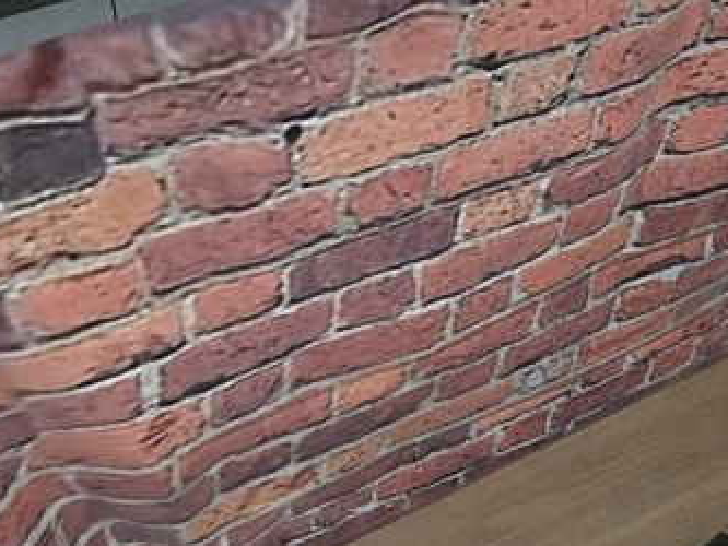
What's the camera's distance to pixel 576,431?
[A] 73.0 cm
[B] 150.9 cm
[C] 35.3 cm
[B] 150.9 cm
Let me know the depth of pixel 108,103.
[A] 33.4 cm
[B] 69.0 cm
[B] 69.0 cm
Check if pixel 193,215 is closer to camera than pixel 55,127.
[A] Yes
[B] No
[B] No
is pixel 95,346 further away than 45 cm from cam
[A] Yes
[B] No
[A] Yes
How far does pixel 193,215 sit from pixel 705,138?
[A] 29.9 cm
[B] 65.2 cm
[B] 65.2 cm
